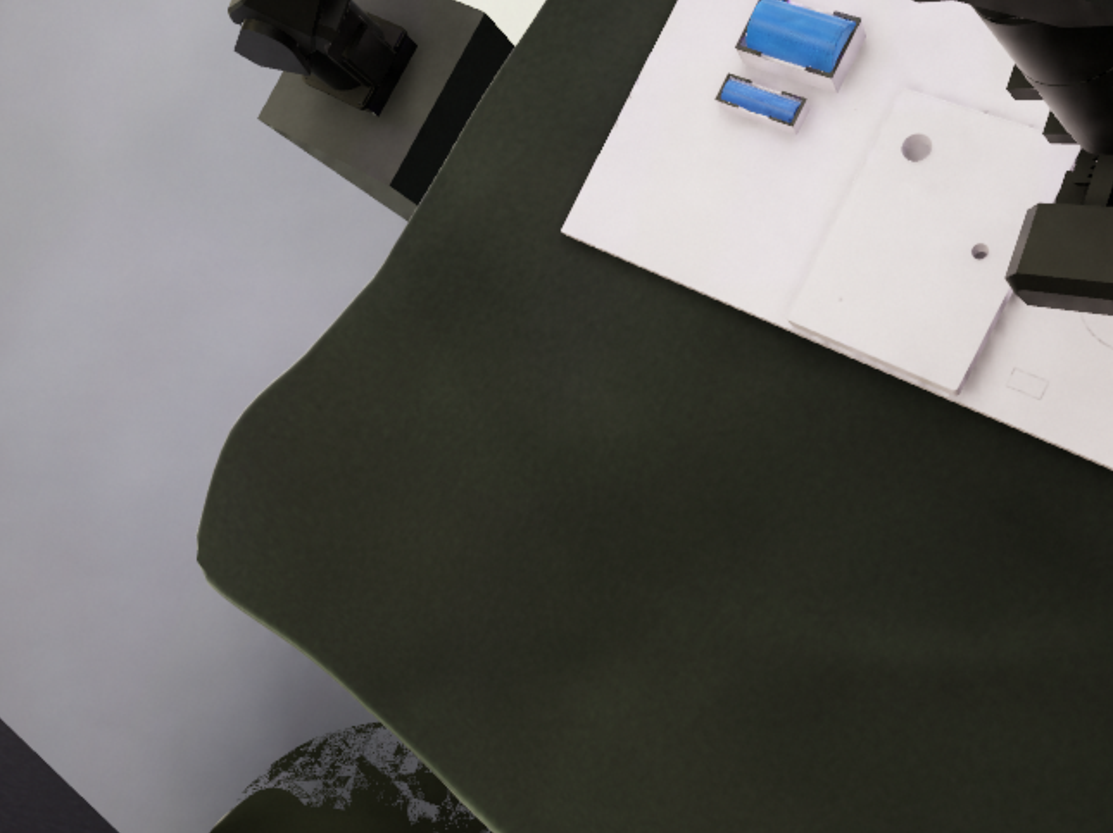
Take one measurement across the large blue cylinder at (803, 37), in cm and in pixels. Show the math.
Actual size ~ 6.0 cm
Opposite edges: (749, 21), (841, 48)
Size in pixels = sqrt((841 - 749)**2 + (48 - 21)**2) = 96 px
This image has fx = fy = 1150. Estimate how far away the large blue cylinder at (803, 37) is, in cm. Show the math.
Depth = focal length * actual size / size in pixels = 1150 * 6.0 / 96 = 71.9 cm
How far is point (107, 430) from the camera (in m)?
1.856
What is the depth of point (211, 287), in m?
1.831
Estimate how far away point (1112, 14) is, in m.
0.376
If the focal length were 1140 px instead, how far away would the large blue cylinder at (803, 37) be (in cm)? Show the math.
Depth = focal length * actual size / size in pixels = 1140 * 6.0 / 96 = 71.2 cm
